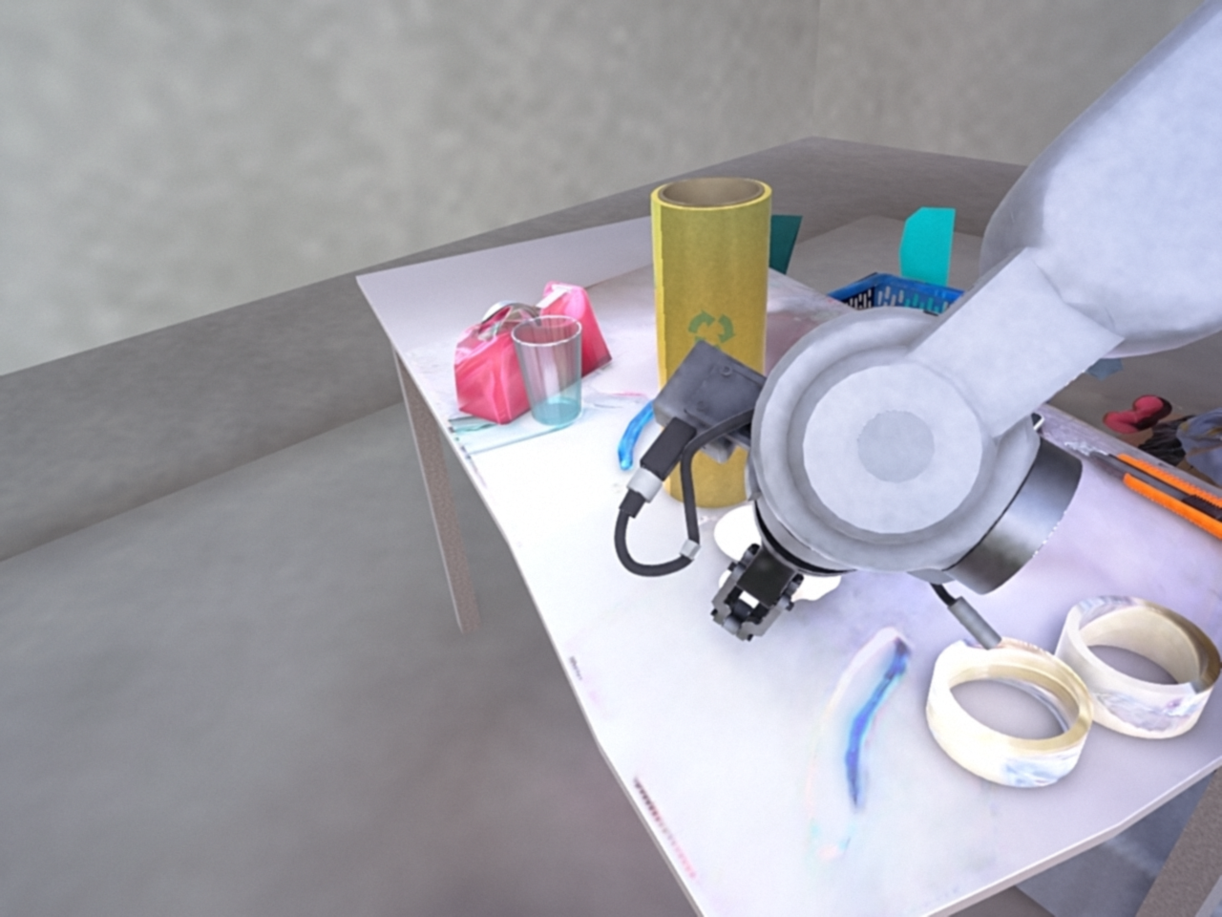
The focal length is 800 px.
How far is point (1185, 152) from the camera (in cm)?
21.4
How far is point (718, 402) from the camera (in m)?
0.355
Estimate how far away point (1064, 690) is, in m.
0.492
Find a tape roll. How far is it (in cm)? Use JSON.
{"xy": [959, 667], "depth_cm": 52.2}
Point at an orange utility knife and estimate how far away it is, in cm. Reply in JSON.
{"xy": [1174, 493], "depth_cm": 67.5}
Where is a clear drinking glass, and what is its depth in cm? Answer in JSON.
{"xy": [540, 351], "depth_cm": 79.4}
